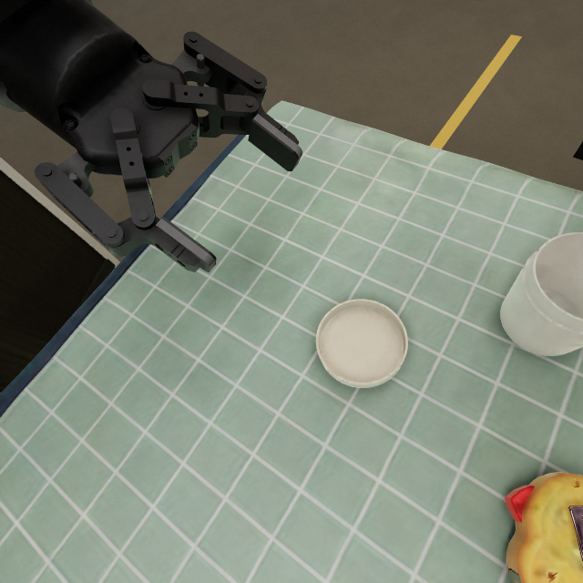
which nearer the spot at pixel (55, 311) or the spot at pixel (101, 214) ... spot at pixel (101, 214)
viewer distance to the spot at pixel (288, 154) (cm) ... 24
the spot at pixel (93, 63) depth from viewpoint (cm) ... 20
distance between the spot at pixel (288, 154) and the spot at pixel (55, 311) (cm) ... 101
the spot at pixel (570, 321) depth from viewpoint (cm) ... 24
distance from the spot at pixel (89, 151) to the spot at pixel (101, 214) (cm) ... 4
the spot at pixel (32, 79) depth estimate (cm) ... 20
